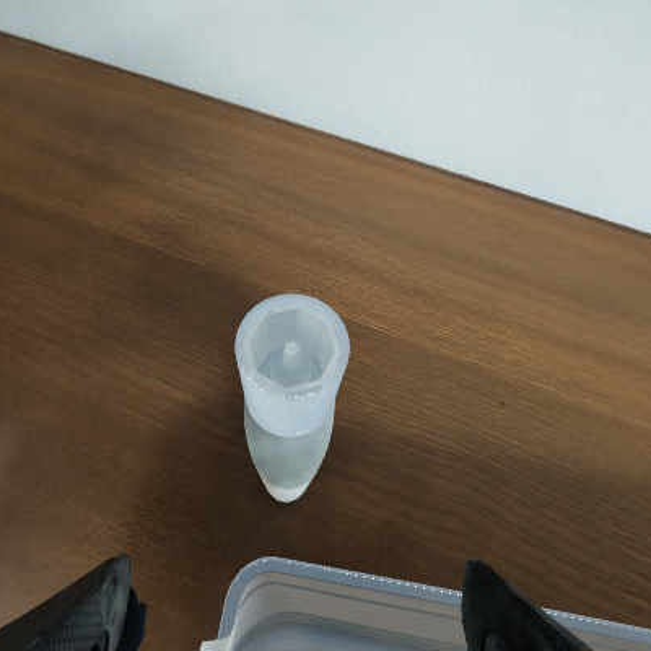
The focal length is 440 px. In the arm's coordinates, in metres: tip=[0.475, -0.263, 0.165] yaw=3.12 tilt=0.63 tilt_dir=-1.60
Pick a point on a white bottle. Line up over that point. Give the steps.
White bottle: pixel (280, 461)
Where the gripper would land: (287, 549)
Offset right in the picture ≈ -0.005 m
Offset up in the picture ≈ 0.029 m
Picture right, in the arm's axes = (cos(yaw), sin(yaw)) = (cos(3.12), sin(3.12)) = (-1.000, 0.022)
Picture up, in the arm's axes = (-sin(yaw), cos(yaw)) = (-0.022, -1.000)
Move = offset right × picture right + offset up × picture up = -0.005 × (-1.000, 0.022) + 0.029 × (-0.022, -1.000) = (0.004, -0.029) m
Target = tip + move = (0.475, -0.263) + (0.004, -0.029) = (0.479, -0.292) m
Distance to move = √(0.004² + (-0.029)²) = 0.029 m
Lined up to begin with (within 0.02 m)? 0.029 ≥ 0.02, so no
